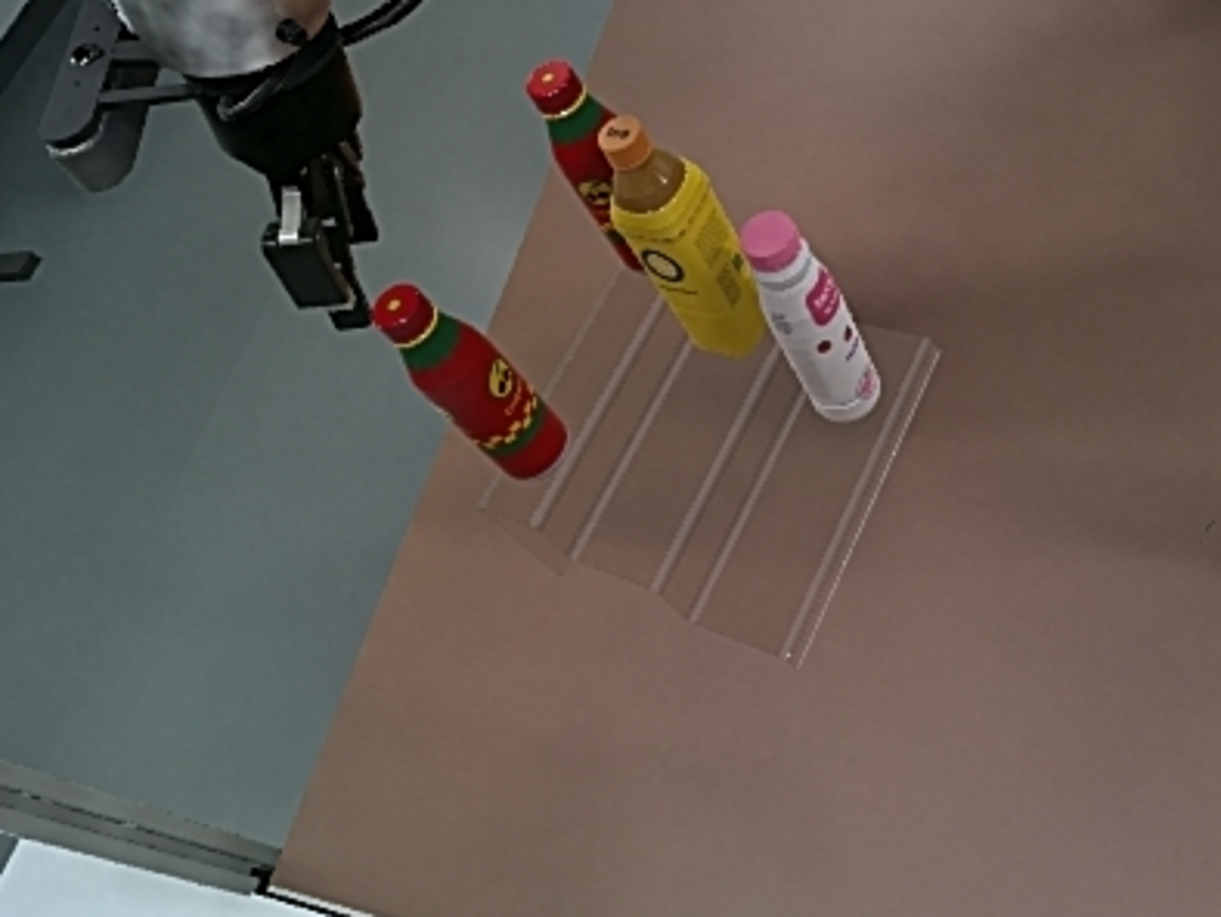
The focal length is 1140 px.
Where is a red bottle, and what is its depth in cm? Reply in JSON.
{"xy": [478, 370], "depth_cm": 74.4}
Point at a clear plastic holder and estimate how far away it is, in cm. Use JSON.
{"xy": [674, 494], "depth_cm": 86.1}
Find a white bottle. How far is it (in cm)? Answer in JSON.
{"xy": [838, 364], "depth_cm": 84.1}
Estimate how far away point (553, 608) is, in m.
0.942
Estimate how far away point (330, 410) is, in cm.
225.3
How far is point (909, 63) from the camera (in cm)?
113.0
